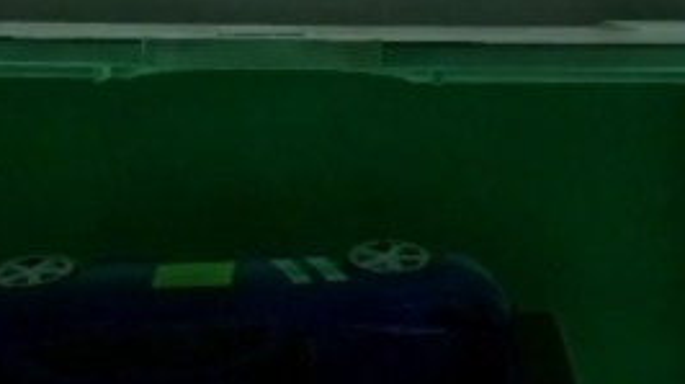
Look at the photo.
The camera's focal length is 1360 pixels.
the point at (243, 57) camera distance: 0.125 meters
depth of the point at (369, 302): 0.149 meters
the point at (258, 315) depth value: 0.149 meters
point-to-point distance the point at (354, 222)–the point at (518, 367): 0.049 meters
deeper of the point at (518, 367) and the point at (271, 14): the point at (271, 14)
